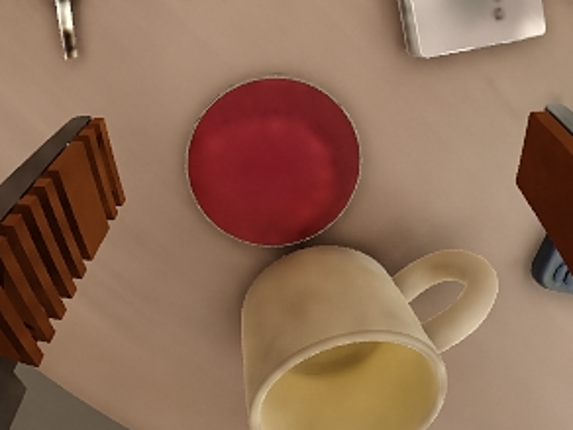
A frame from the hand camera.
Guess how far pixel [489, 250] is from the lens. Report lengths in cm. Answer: 27.0
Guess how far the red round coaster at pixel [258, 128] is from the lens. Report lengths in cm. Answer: 22.0
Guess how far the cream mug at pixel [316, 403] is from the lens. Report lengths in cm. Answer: 24.9
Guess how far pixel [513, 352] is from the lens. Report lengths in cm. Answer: 31.0
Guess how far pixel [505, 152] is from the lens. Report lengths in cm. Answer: 24.6
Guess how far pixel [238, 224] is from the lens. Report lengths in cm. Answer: 23.8
